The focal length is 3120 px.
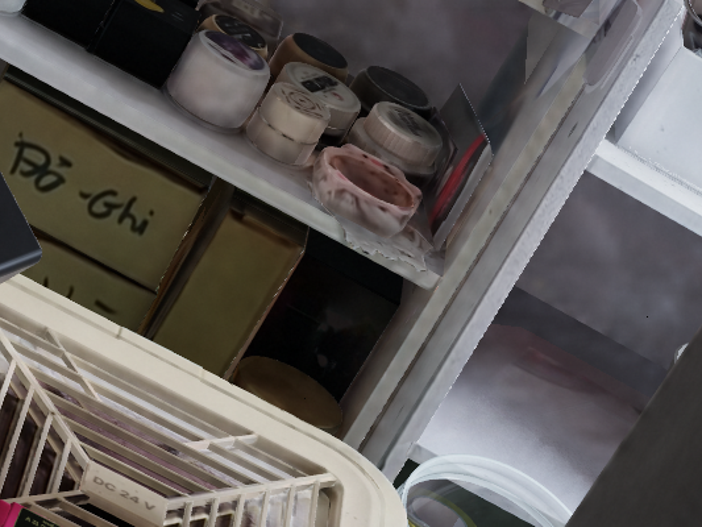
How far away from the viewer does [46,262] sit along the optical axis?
1.257 meters

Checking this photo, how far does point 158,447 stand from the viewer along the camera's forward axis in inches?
43.29

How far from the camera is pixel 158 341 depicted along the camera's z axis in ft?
4.119

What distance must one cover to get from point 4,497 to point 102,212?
237mm

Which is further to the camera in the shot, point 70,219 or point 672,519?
point 70,219

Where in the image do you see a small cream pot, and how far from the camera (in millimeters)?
(290,129), 1248 millimeters

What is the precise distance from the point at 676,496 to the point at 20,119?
0.761 meters

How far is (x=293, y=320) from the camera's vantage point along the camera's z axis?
1.306m

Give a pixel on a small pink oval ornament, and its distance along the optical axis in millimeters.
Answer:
(341, 181), 1234 millimeters

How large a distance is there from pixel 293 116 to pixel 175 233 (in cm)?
6.6

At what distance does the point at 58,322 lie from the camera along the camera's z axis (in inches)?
44.90

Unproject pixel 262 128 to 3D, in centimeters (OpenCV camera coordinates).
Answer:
(-3.5, -5.4, 125.1)

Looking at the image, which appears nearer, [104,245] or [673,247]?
[104,245]

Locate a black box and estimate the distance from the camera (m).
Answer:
[144, 34], 1.243 m

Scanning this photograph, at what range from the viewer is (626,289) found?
141.0 cm

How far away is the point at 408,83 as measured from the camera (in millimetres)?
1342

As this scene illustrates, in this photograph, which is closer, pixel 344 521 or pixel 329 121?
pixel 344 521

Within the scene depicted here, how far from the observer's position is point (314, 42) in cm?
133.4

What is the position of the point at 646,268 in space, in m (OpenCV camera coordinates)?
(0.133, 0.002, 1.406)

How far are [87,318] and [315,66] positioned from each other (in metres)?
0.211
